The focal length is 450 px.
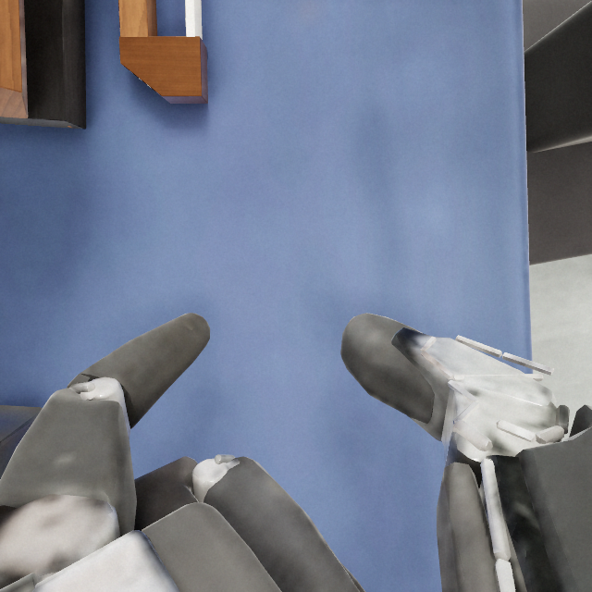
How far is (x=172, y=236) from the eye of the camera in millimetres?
164

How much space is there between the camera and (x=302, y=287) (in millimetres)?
166

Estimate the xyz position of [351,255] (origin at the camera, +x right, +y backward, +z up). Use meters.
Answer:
(0.020, -0.164, 0.015)

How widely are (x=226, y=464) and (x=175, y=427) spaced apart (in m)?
0.087

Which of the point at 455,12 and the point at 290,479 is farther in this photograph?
the point at 290,479

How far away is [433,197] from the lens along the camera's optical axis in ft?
0.523

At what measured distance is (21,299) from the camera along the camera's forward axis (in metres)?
0.170

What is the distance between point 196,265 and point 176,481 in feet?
0.289

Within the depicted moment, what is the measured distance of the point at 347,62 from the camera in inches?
6.01

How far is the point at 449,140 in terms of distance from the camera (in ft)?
0.512

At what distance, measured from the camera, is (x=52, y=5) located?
0.138 m

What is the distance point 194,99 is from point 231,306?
7.2 cm

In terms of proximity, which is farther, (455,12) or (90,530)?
(455,12)

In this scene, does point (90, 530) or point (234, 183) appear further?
point (234, 183)

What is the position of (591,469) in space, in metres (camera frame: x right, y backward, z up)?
(0.044, -0.067, -0.026)

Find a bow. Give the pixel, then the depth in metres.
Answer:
(164, 60), 0.144 metres

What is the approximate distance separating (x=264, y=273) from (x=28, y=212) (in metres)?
0.088

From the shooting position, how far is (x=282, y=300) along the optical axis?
6.59 inches
